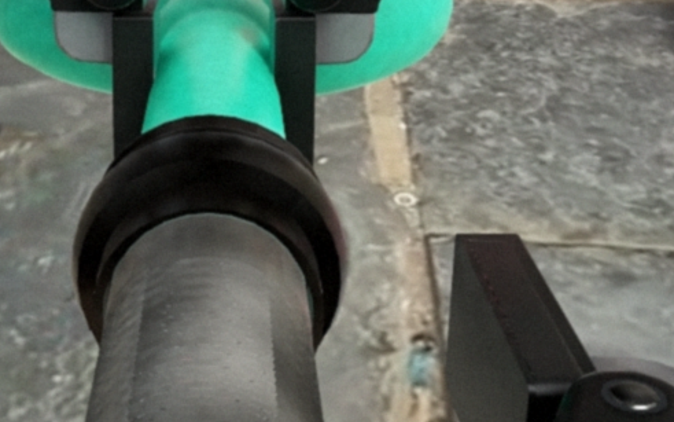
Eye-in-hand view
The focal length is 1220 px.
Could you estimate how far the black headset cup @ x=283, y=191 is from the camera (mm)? 162 mm
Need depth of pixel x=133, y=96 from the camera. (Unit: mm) 233 mm
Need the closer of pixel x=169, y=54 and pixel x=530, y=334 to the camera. pixel x=530, y=334
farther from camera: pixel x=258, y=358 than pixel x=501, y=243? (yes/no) no
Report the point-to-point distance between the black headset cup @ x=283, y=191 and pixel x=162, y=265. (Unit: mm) 27 mm
